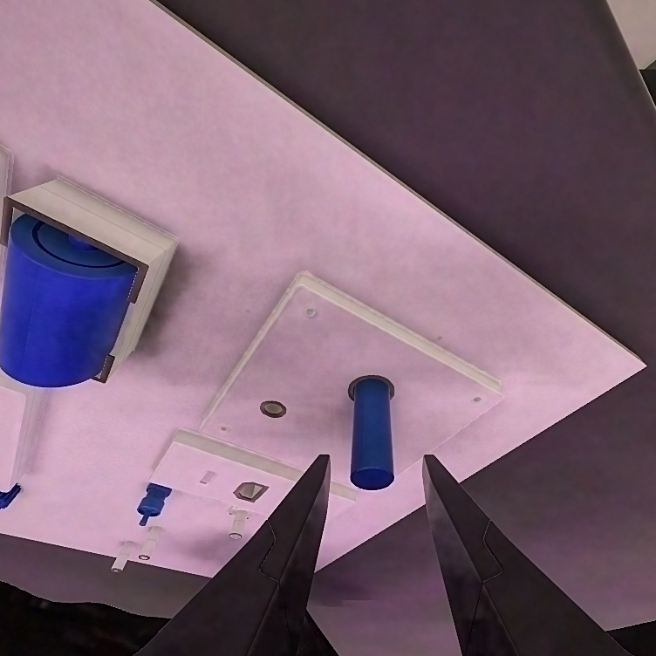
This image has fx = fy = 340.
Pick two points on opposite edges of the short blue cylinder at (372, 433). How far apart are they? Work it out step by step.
Real span ≈ 4.4 cm
Edges: (372, 378), (372, 490)
Apparent span = 490 - 378 = 112 px
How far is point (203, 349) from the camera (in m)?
0.15
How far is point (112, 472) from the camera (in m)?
0.21
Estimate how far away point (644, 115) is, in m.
0.11
